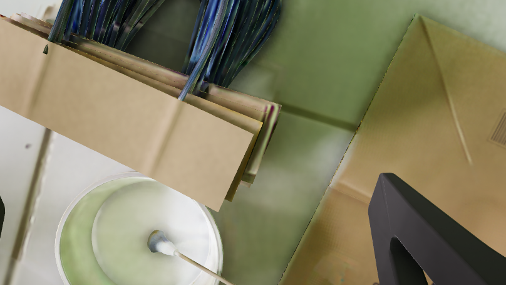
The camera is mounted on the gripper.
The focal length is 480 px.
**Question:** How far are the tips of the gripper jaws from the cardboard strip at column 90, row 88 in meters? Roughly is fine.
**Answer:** It's 0.16 m.

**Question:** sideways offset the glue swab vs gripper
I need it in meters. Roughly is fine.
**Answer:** Maybe 0.03 m to the left.

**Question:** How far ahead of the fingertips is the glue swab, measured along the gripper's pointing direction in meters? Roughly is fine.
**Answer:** Around 0.12 m forward.

